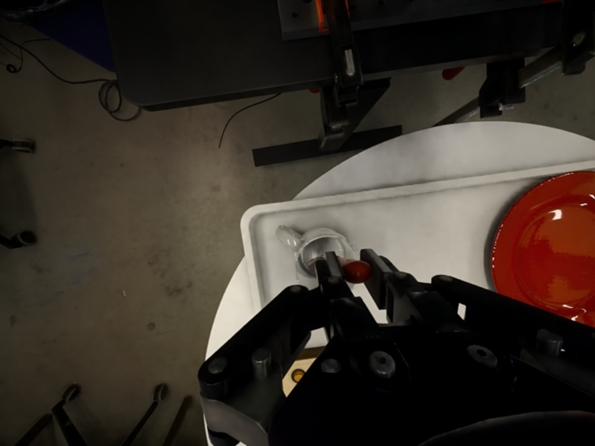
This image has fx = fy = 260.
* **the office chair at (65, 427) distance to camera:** 109 cm
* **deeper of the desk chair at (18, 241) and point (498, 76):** the desk chair at (18, 241)
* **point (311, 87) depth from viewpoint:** 25 cm
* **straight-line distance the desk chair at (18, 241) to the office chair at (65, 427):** 81 cm
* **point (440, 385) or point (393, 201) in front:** point (440, 385)
